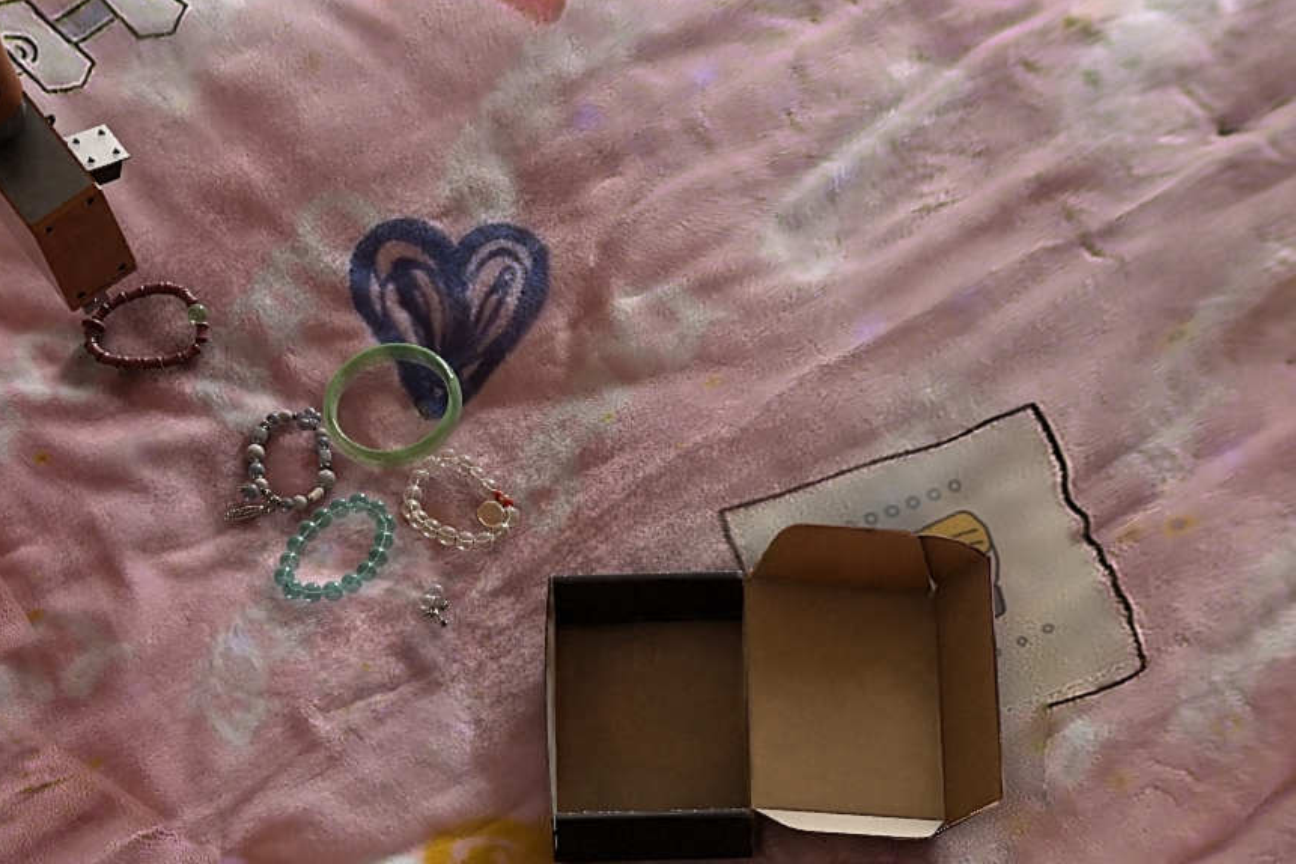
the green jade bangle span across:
0.08 meters
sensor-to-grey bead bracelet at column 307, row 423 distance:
3.80 meters
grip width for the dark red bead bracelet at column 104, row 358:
0.07 meters
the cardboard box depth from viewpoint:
3.59 meters
